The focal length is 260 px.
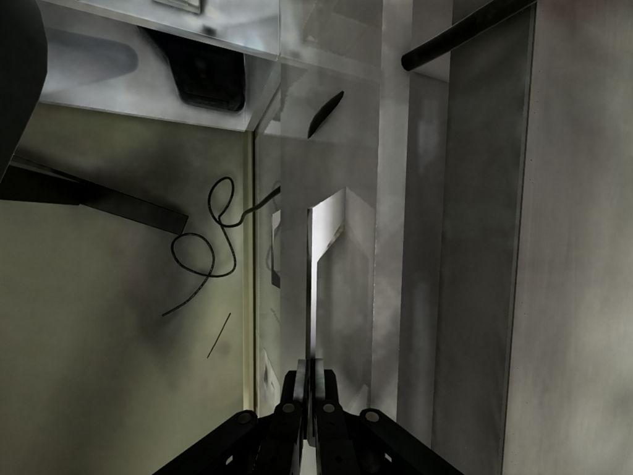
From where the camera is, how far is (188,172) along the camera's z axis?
34.03 inches

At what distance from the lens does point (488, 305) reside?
11.9cm

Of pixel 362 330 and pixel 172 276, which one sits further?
pixel 172 276

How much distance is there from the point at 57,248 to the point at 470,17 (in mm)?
1050

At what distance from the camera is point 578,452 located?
143 mm

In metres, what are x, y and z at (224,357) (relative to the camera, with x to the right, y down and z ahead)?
(-0.344, 0.449, 0.958)

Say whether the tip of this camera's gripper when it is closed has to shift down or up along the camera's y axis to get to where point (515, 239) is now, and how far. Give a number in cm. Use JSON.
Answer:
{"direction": "up", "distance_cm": 8.3}

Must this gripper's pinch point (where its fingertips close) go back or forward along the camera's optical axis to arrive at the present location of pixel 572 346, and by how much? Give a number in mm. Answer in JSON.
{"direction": "back", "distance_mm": 29}

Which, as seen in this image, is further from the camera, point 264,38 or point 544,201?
point 264,38

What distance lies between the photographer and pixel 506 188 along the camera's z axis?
0.11 m

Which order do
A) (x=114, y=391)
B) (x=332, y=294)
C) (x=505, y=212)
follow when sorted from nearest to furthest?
1. (x=505, y=212)
2. (x=332, y=294)
3. (x=114, y=391)

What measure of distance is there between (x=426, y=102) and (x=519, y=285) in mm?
284

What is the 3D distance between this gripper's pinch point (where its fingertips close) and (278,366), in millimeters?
494

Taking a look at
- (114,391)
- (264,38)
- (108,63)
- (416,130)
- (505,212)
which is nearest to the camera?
(505,212)

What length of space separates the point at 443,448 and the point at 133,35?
103.9 cm

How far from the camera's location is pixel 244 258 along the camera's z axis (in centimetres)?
95.6

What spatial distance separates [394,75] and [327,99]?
0.06 m

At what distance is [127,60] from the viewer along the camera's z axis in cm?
69.6

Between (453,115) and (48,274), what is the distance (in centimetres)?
106.2

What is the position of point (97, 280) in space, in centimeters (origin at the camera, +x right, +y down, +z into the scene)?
(-67.6, 13.3, 79.0)

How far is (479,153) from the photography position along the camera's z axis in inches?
4.78

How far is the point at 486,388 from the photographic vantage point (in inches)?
4.74

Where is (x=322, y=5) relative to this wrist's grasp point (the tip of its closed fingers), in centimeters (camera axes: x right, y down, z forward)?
(0.8, -24.9, 2.1)

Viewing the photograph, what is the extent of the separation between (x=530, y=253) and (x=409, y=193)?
0.713ft

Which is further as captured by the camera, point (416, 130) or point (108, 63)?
point (108, 63)

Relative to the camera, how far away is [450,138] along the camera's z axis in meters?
0.14

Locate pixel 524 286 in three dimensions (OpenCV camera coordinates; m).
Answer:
(0.090, 0.021, 0.110)
